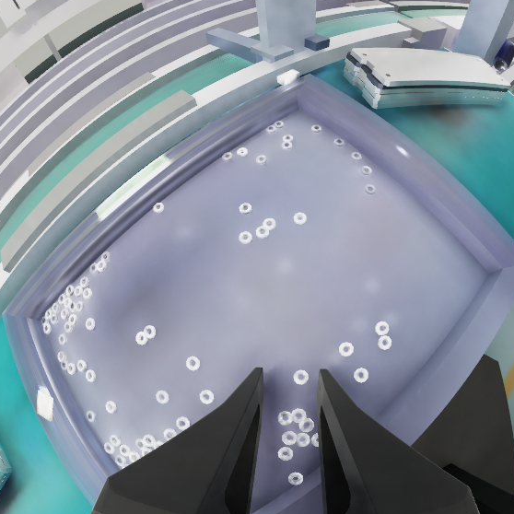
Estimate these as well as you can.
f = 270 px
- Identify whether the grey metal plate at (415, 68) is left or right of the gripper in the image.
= right
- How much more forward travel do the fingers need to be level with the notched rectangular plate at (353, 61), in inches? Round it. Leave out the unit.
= 5
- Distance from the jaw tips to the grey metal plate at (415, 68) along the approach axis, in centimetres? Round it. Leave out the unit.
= 12
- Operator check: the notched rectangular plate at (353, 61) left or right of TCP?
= right
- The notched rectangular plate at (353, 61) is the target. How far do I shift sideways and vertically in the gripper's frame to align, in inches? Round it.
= right by 2, up by 7
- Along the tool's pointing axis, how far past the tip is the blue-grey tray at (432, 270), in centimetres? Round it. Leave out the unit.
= 4
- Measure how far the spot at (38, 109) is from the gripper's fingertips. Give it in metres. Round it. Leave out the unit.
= 0.40
